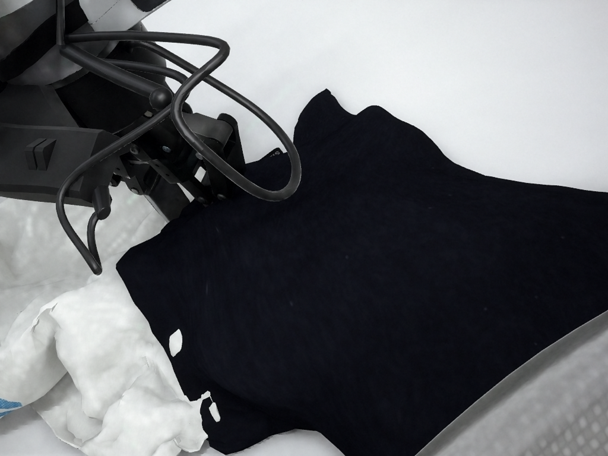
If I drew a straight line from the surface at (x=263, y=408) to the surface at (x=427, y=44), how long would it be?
31.3 centimetres
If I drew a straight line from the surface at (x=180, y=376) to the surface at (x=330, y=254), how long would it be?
11.7 centimetres
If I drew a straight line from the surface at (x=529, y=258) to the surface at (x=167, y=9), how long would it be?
48.0 centimetres
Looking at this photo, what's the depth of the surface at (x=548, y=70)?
67.6 centimetres
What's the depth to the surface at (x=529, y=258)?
50.9 centimetres
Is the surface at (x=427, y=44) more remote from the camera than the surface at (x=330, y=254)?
Yes
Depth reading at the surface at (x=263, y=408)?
55.0 centimetres
